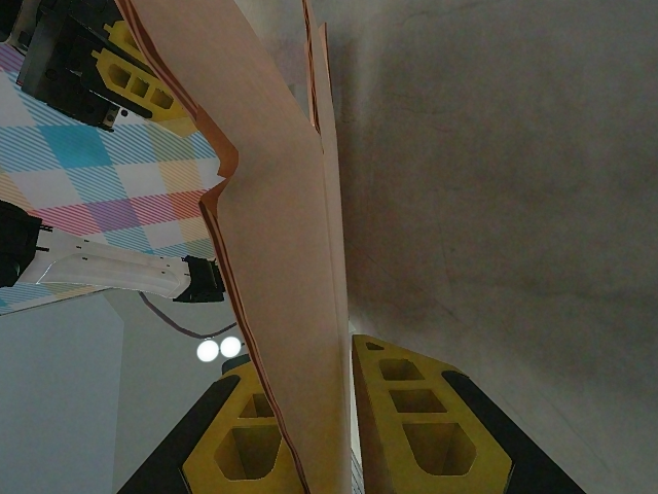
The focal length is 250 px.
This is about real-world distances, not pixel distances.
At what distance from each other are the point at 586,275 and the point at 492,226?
0.094ft

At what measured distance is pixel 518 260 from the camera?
3.38 inches

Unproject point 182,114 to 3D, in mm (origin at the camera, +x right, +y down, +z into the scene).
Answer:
(-96, -87, 163)

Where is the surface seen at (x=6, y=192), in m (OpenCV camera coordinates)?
(-0.679, -0.114, 0.524)

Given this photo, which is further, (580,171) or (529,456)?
(580,171)

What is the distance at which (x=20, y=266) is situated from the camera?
0.290 m

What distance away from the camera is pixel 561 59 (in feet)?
0.214

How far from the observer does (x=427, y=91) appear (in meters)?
0.101

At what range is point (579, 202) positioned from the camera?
69 mm

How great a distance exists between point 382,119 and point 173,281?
1.454ft

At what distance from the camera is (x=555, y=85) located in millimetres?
67

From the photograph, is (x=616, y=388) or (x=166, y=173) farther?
(x=166, y=173)

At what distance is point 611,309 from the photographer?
68 mm

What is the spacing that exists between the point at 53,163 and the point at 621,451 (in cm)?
84.7

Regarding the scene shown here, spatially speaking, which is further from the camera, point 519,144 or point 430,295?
point 430,295

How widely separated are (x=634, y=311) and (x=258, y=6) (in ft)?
1.093

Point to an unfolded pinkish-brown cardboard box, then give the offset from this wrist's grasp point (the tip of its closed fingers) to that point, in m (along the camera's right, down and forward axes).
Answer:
(258, 258), offset (-0.009, -0.037, -0.073)

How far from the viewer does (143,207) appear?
66.6 centimetres
